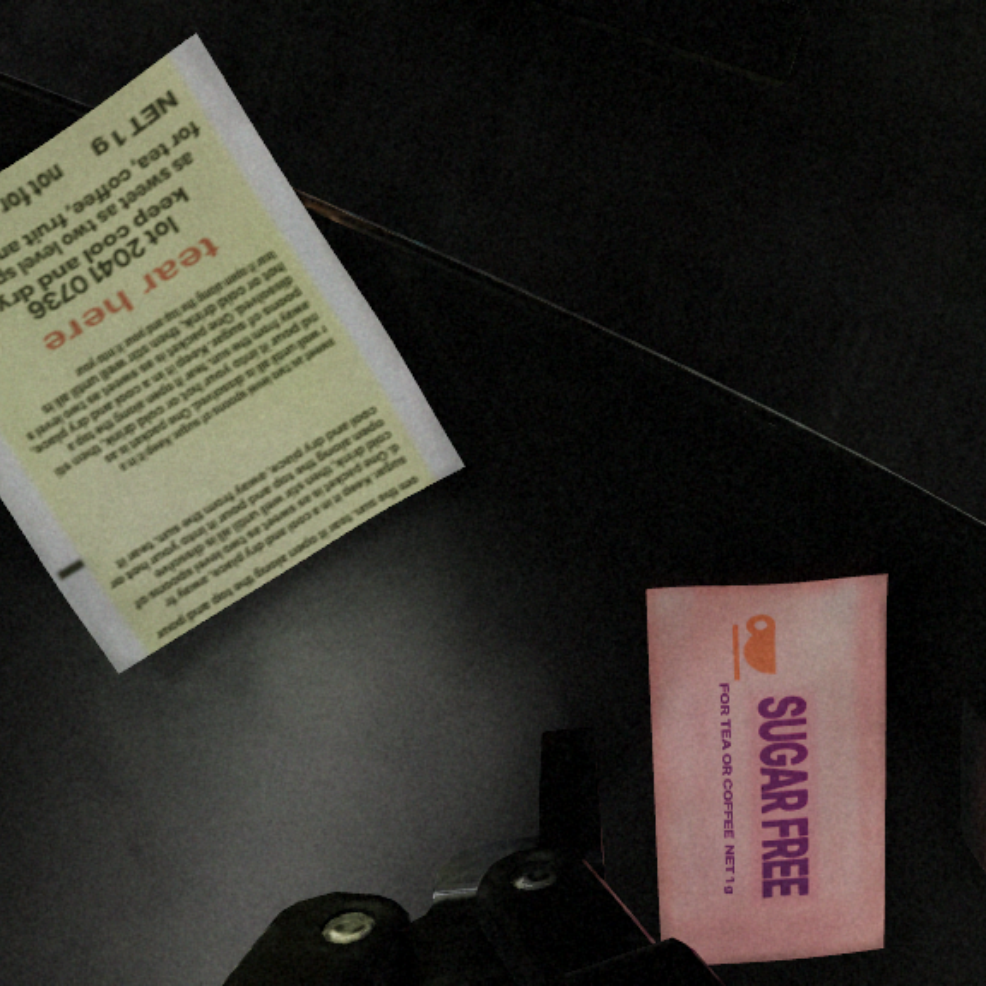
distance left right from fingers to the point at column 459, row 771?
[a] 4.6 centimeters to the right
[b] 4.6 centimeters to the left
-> [b] 4.6 centimeters to the left
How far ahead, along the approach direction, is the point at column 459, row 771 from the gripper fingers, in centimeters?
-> 0.7 centimeters.
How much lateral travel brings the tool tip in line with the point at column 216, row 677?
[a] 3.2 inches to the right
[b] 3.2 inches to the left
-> [b] 3.2 inches to the left
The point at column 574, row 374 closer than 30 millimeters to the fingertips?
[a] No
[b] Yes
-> [a] No
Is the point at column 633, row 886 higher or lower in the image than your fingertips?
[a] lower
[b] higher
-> [a] lower
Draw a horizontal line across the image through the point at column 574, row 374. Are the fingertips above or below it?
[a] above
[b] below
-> [b] below
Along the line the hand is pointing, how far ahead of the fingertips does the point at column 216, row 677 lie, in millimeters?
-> 7 millimeters.
